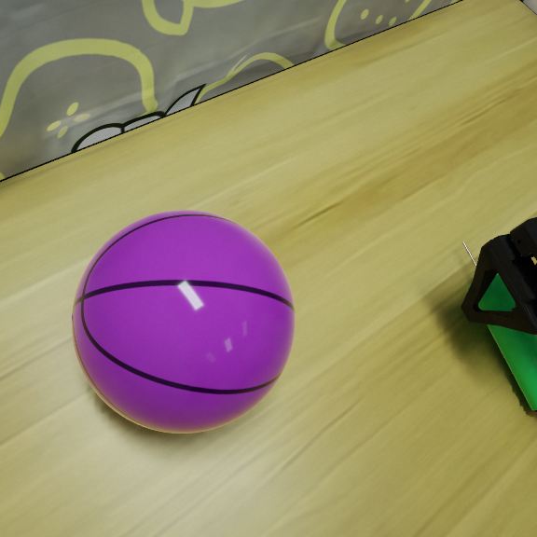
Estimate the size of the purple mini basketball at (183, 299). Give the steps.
Real size: about 11.8 cm
Endpoints: (183, 209), (183, 433)
Size in the image = 433 - 209 = 224 px
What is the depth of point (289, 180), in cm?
41.3
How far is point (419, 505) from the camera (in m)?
0.317
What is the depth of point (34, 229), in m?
0.348
